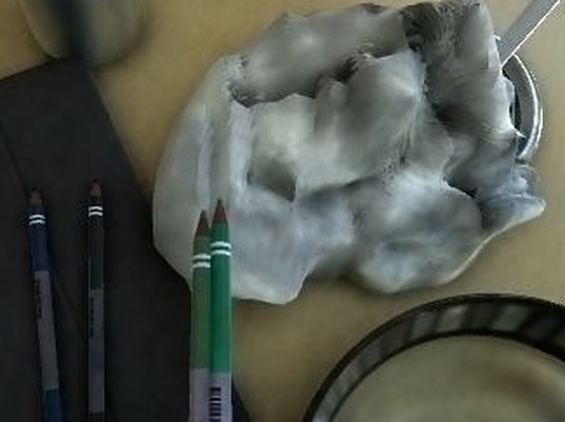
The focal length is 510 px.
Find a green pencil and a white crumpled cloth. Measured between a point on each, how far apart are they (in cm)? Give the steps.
Green pencil: at (218, 332), depth ≈ 16.6 cm
White crumpled cloth: at (310, 113), depth ≈ 24.4 cm
Gap across the image ≈ 10.2 cm
Depth gap = 24.4 − 16.6 = 7.8 cm
Straight-line distance = √(gap across the image² + depth gap²) = √(10.2² + 7.8²) = 12.8 cm
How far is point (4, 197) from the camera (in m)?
0.284
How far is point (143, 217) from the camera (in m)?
0.282
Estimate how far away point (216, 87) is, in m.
0.264
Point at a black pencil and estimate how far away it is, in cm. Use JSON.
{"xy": [94, 259], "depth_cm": 26.7}
